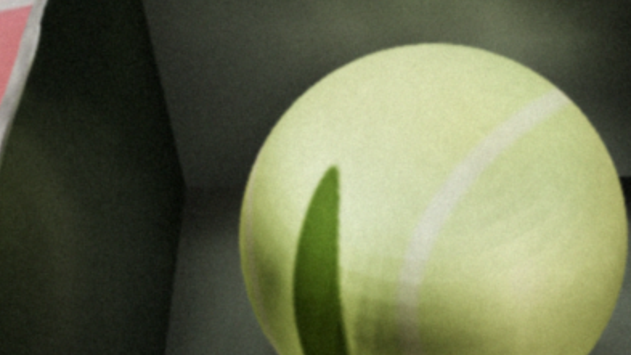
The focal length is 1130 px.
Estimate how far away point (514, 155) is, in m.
0.16
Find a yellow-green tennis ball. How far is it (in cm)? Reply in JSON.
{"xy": [461, 217], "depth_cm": 15.3}
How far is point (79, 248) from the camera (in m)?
0.16
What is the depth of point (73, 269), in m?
0.15
